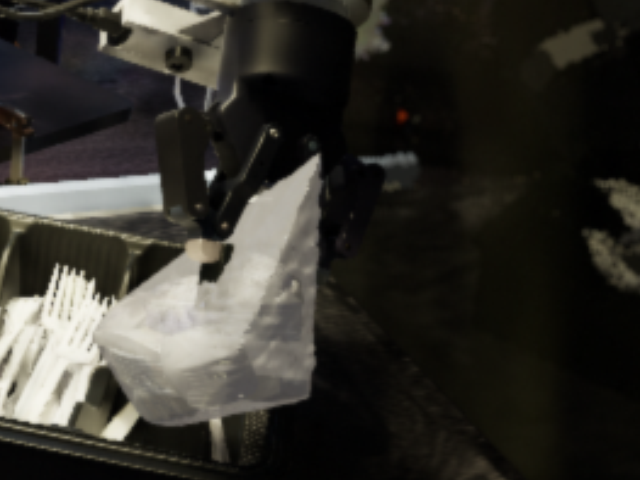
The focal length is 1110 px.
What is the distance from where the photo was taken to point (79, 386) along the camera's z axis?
2.306 ft

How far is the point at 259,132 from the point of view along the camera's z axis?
1.947ft

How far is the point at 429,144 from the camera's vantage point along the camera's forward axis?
777 millimetres

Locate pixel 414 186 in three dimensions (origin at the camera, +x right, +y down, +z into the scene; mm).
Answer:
(65, -38, 797)

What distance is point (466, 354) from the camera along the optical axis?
76.8 cm

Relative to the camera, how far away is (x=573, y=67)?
655mm

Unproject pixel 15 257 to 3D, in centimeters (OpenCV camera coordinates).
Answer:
(-21.5, 1.3, 76.6)

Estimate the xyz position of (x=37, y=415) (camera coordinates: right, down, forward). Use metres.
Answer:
(-0.174, 0.109, 0.673)

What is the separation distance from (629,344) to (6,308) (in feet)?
1.31

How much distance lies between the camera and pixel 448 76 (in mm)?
751

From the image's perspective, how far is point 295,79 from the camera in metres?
0.58

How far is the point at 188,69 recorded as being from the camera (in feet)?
2.20

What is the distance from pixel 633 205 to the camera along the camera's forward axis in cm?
63.0
